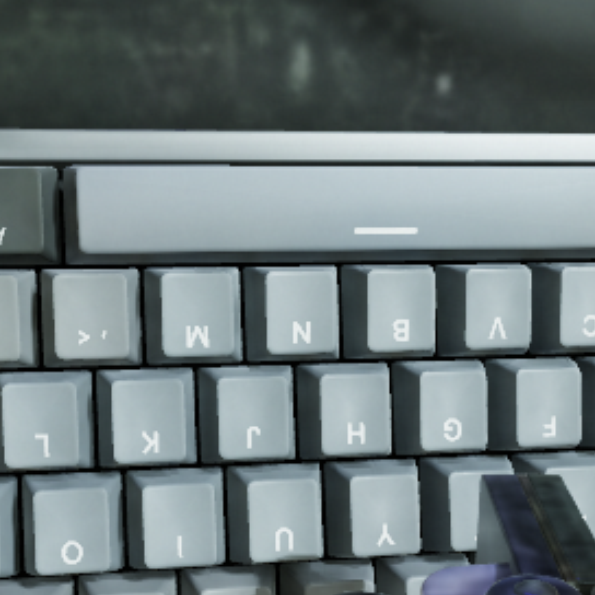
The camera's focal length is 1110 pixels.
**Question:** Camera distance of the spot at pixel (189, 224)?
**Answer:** 20.4 cm.

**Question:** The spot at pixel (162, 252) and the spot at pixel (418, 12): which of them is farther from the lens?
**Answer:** The spot at pixel (418, 12).

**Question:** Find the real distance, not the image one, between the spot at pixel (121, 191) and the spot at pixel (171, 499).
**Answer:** 5.6 cm.

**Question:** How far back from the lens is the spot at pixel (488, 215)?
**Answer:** 21.4 cm.

